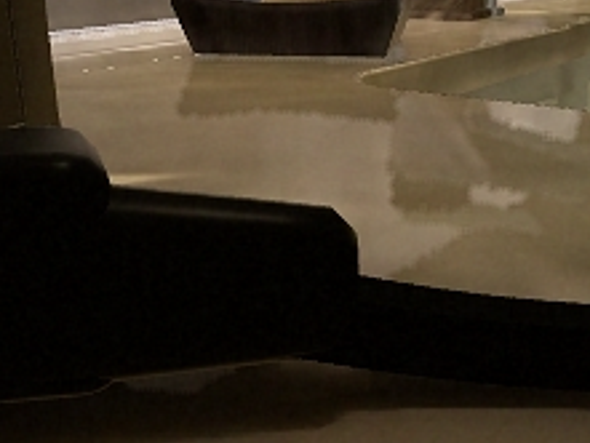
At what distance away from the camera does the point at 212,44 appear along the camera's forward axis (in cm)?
31.7

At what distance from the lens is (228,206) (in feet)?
0.226

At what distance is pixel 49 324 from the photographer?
0.213ft

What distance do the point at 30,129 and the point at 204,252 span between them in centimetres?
2.3

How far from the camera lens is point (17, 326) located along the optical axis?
6.5 centimetres

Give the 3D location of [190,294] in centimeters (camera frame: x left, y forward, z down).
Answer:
(0.9, 6.6, 0.7)

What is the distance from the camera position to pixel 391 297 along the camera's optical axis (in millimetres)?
73

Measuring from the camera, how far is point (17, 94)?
14.6cm

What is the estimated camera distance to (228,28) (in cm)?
31.2

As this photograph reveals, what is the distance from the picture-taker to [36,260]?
6.4cm

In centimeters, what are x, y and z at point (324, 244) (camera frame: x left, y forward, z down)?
(-0.2, 6.9, 0.2)
